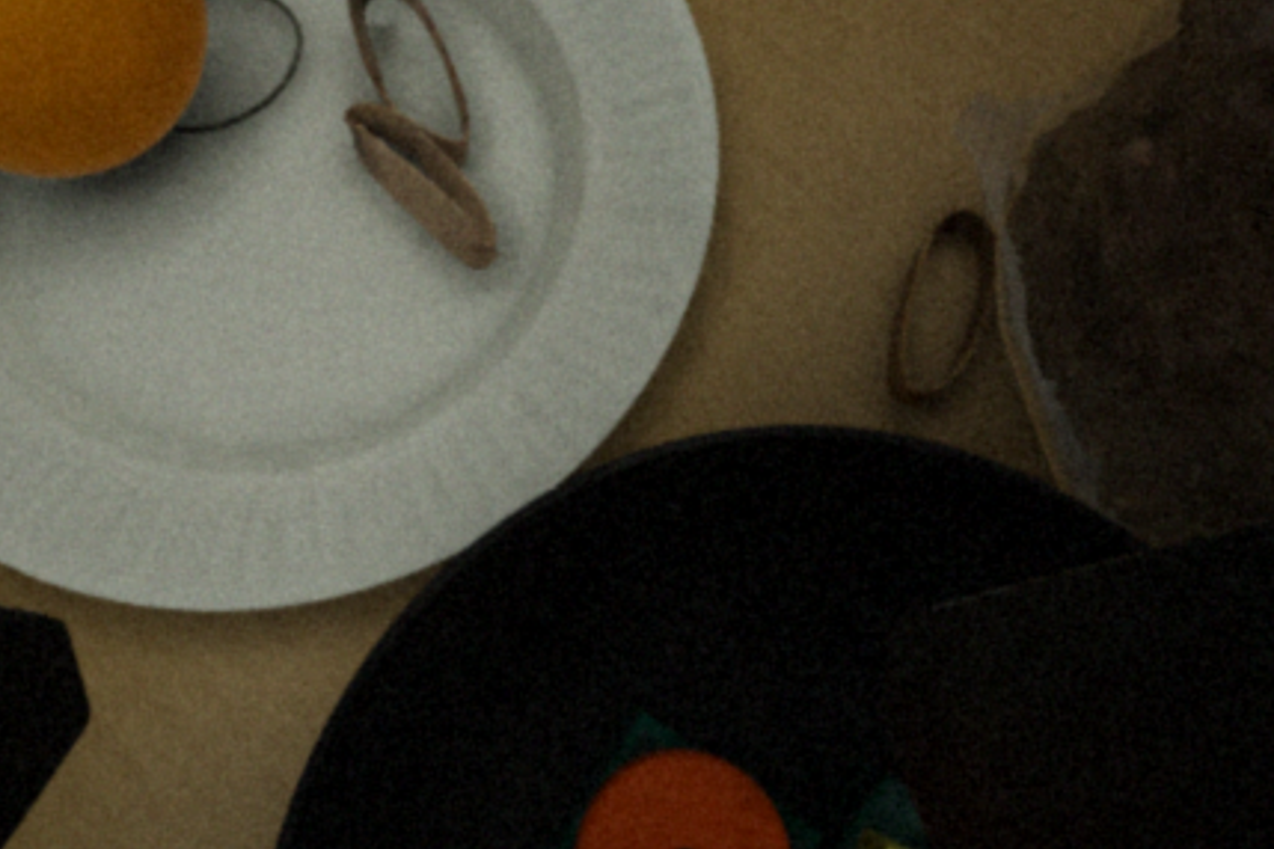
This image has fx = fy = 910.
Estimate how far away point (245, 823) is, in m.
0.202
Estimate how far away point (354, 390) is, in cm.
22.7
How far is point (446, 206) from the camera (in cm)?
22.5
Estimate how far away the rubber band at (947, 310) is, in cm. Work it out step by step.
Physical size ≈ 2.1 cm
Endpoints: (900, 295), (985, 323)
Size in pixels = √((985 - 900)² + (323 - 295)²) = 89 px
Depth = focal length · physical size / size in pixels = 910 · 2.1 / 89 = 21.5 cm
